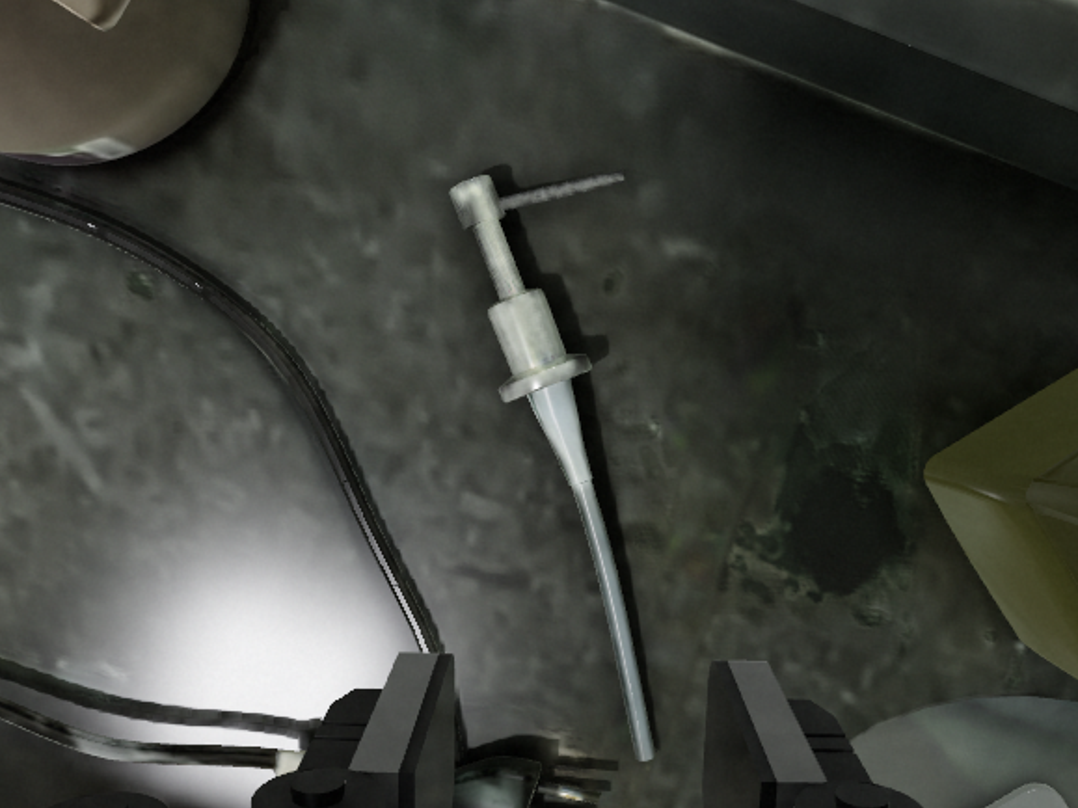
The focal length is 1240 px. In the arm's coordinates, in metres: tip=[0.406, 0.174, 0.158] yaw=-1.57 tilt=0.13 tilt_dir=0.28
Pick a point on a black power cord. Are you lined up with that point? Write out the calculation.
Black power cord: at (363, 518)
Where the gripper would land: (594, 524)
Offset right in the picture ≈ -0.069 m
Offset up in the picture ≈ -0.001 m
Picture right, in the arm's axes = (cos(yaw), sin(yaw)) = (cos(-1.57), sin(-1.57)) = (0.001, -1.000)
Picture up, in the arm's axes = (-sin(yaw), cos(yaw)) = (1.000, 0.001)
Move = offset right × picture right + offset up × picture up = -0.069 × (0.001, -1.000) + (-0.001) × (1.000, 0.001) = (-0.001, 0.069) m
New position = tip + move = (0.406, 0.174) + (-0.001, 0.069) = (0.405, 0.243) m
Distance to move = √((-0.001)² + 0.069²) = 0.069 m
Lined up (within 0.02 m)? 0.069 ≥ 0.02, so no
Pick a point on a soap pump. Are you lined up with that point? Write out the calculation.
Soap pump: at (535, 375)
Where the gripper would land: (594, 524)
Offset right in the picture ≈ -0.018 m
Offset up in the picture ≈ 0.044 m
Picture right, in the arm's axes = (cos(yaw), sin(yaw)) = (cos(-1.57), sin(-1.57)) = (0.001, -1.000)
Picture up, in the arm's axes = (-sin(yaw), cos(yaw)) = (1.000, 0.001)
Move = offset right × picture right + offset up × picture up = -0.018 × (0.001, -1.000) + 0.044 × (1.000, 0.001) = (0.044, 0.018) m
New position = tip + move = (0.406, 0.174) + (0.044, 0.018) = (0.450, 0.192) m
Distance to move = √(0.044² + 0.018²) = 0.048 m
Lined up (within 0.02 m)? 0.048 ≥ 0.02, so no
